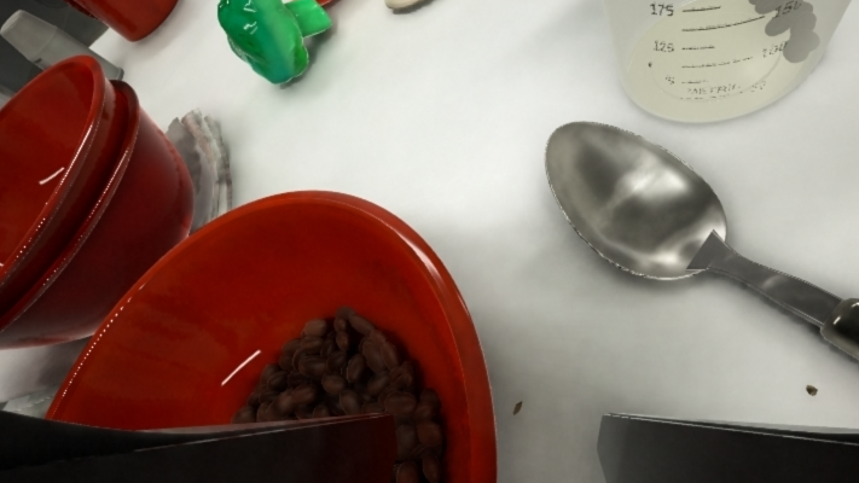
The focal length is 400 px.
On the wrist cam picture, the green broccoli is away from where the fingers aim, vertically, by 11 centimetres up.
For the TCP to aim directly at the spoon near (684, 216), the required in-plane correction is 6 centimetres to the right and 3 centimetres up.
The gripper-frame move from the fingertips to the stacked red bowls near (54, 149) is 27 centimetres to the left, 4 centimetres up and 19 centimetres forward.
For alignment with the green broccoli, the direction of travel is left.
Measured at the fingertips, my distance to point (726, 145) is 12 centimetres.
